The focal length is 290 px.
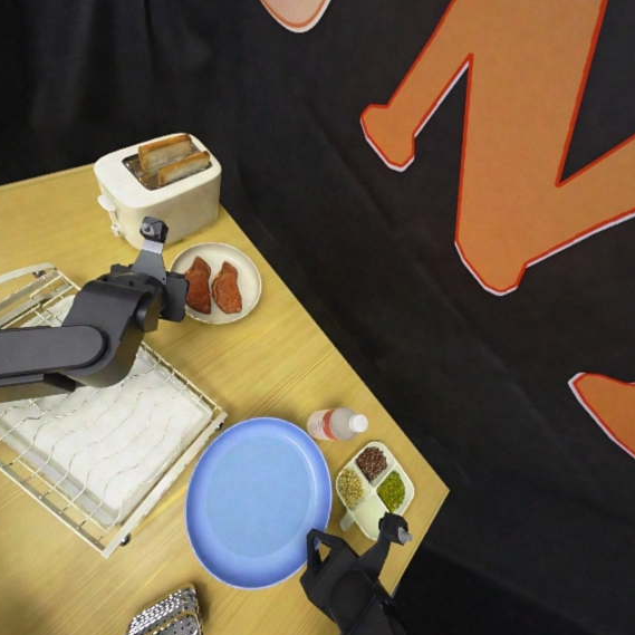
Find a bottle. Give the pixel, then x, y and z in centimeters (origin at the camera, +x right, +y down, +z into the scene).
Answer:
(328, 430), at (1.9, 22.0, 55.9)

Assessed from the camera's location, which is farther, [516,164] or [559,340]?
[559,340]

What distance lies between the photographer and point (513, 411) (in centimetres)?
58.2

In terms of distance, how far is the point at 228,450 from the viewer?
1.466 feet

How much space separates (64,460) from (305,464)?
414 mm

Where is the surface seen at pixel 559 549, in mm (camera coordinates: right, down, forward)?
(566, 545, 694)

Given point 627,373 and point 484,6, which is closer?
point 484,6

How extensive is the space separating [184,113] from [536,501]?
141.2 cm

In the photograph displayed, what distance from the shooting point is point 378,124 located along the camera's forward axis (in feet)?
1.522

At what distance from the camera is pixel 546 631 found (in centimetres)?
85.8

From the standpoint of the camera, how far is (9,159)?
0.880 metres

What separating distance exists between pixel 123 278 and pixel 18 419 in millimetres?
373

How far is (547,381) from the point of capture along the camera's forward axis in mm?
504

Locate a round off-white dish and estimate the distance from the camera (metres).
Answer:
(214, 258), 0.719 metres

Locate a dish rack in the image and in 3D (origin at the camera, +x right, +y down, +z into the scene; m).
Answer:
(190, 454), at (-0.204, 0.218, 0.445)

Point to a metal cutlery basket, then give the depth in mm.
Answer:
(183, 623), 463 mm

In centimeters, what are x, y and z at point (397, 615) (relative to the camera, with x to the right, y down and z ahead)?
(8.6, 32.2, 31.1)

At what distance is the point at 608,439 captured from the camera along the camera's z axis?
1.593 ft

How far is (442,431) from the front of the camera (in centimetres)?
77.5

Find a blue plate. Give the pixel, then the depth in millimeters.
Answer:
[262, 536], 414 millimeters

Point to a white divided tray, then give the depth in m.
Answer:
(362, 516), 0.646 m

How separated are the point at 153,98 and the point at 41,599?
122.9cm

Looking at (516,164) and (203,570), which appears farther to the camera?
(203,570)
